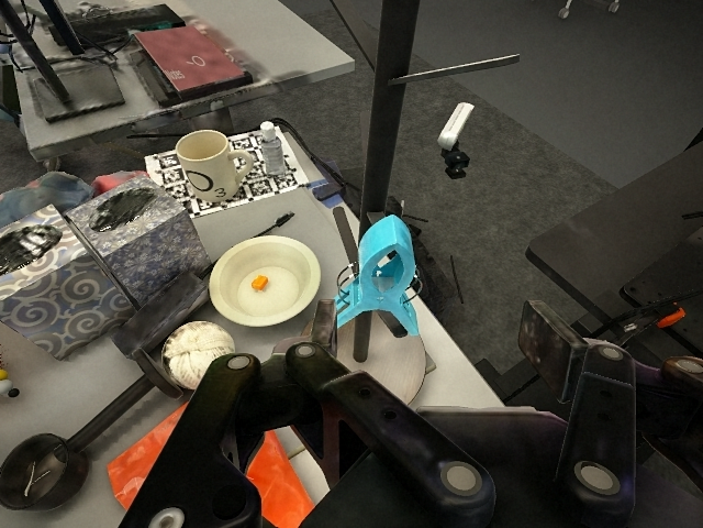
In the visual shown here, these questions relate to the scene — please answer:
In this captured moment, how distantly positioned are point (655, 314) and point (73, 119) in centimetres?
113.1

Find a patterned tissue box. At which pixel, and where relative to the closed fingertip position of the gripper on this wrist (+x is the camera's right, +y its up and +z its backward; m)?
(62, 282), offset (-0.367, -0.001, -0.286)

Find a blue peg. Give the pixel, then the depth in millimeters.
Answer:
[392, 299], 267 millimeters

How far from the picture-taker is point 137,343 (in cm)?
48.8

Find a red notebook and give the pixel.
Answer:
(175, 57)

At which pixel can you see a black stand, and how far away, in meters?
[383,131], 0.244 meters

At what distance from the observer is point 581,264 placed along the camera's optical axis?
58.7cm

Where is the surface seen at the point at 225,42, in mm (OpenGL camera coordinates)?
(-355, 624, -1111)

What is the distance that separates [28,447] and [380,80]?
0.514 meters

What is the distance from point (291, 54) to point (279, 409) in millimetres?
1146

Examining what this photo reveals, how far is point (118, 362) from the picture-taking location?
51.8 centimetres

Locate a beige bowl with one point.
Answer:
(269,308)

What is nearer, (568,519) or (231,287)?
(568,519)

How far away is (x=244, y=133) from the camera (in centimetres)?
84.0

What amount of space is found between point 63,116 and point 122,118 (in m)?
0.118

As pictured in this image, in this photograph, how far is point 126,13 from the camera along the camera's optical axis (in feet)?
3.829

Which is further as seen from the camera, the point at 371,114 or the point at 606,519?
the point at 371,114

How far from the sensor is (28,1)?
127.2 cm

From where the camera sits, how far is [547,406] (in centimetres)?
114.4

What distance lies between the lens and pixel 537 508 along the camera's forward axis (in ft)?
0.233

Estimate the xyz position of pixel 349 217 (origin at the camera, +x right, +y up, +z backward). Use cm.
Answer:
(-0.3, 8.2, -69.6)

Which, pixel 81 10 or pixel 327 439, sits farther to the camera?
pixel 81 10
